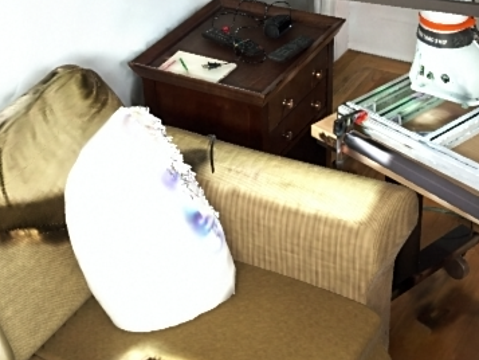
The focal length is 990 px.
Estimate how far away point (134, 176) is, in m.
2.058
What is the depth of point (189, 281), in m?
2.091
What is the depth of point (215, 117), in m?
2.711
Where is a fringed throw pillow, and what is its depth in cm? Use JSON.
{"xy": [137, 242], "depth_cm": 205.7}
